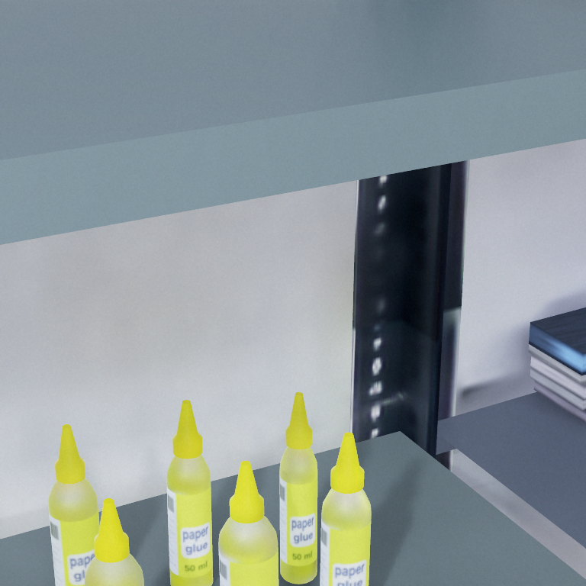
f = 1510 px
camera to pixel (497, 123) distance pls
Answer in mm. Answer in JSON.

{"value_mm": 599}

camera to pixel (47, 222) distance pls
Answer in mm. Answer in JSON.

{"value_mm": 520}

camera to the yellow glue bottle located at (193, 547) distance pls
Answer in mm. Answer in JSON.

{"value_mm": 937}

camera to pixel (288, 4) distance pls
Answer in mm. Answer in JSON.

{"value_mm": 711}

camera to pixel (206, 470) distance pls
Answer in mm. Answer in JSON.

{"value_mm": 927}

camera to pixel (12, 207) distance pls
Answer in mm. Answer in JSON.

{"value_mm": 512}

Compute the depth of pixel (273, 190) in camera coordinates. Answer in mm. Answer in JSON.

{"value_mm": 560}

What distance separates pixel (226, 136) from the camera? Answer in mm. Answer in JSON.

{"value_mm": 542}

